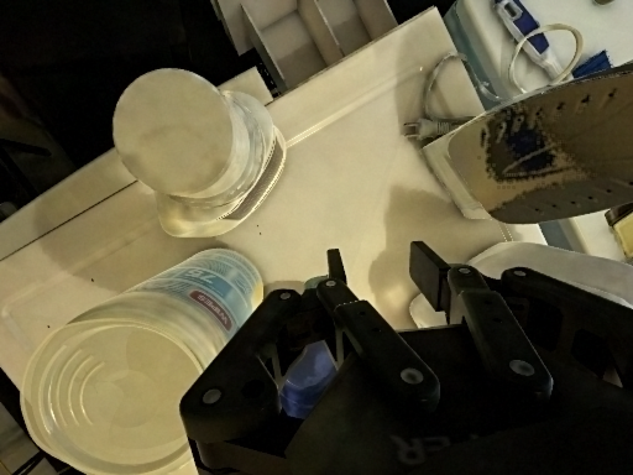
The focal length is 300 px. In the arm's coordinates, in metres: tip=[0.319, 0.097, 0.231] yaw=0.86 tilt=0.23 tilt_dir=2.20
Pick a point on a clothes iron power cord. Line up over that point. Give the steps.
Clothes iron power cord: pixel (461, 55)
Going straight down, the gripper lands at: (330, 228)
Offset right in the picture: about 0.173 m
Offset up in the picture: about 0.194 m
Picture right, in the arm's axes = (cos(yaw), sin(yaw)) = (cos(0.86), sin(0.86)) = (0.652, 0.758)
Picture up, in the arm's axes = (-sin(yaw), cos(yaw)) = (-0.758, 0.652)
Move = offset right * picture right + offset up * picture up = 0.173 * (0.652, 0.758) + 0.194 * (-0.758, 0.652) = (-0.034, 0.258) m
New position = tip + move = (0.319, 0.097) + (-0.034, 0.258) = (0.285, 0.355) m
Distance to move = sqrt((-0.034)^2 + 0.258^2) = 0.260 m
Lined up to begin with (within 0.02 m)? 0.260 >= 0.02, so no
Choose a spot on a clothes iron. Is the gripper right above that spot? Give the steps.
Clothes iron: pixel (495, 162)
Going straight down, the gripper lands at: (330, 228)
Offset right in the picture: about 0.144 m
Offset up in the picture: about 0.057 m
Picture right, in the arm's axes = (cos(yaw), sin(yaw)) = (cos(0.86), sin(0.86)) = (0.652, 0.758)
Picture up, in the arm's axes = (-sin(yaw), cos(yaw)) = (-0.758, 0.652)
Move = offset right * picture right + offset up * picture up = 0.144 * (0.652, 0.758) + 0.057 * (-0.758, 0.652) = (0.051, 0.146) m
New position = tip + move = (0.319, 0.097) + (0.051, 0.146) = (0.370, 0.243) m
Distance to move = sqrt(0.051^2 + 0.146^2) = 0.155 m
Lined up (within 0.02 m)? 0.155 >= 0.02, so no
